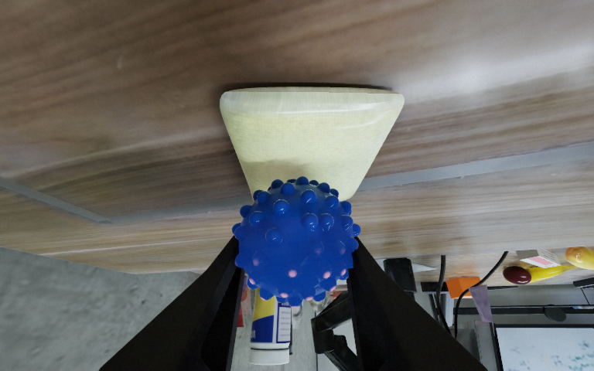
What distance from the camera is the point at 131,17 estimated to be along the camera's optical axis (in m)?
0.090

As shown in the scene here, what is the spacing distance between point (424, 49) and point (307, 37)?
0.046m

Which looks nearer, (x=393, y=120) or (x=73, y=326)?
(x=393, y=120)

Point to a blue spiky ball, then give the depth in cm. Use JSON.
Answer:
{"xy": [306, 239], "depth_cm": 10.1}

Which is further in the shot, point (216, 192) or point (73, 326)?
point (73, 326)

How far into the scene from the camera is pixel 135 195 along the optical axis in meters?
0.212

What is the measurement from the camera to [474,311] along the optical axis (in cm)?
152.4

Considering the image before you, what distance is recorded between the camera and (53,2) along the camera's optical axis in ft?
0.282

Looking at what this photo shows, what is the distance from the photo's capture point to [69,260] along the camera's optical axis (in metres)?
0.417

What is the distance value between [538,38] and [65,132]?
22.8 centimetres

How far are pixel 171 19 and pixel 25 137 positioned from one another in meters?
0.129

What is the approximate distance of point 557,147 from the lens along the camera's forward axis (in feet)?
0.506

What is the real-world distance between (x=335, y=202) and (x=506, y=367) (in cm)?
195.7

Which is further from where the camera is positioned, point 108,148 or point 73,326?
point 73,326

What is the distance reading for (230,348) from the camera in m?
0.111

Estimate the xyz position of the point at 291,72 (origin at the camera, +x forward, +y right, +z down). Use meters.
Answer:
(0.109, -0.002, -0.049)

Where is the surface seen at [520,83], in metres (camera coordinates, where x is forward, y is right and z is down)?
(0.114, 0.100, -0.046)

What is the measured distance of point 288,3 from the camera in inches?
3.38
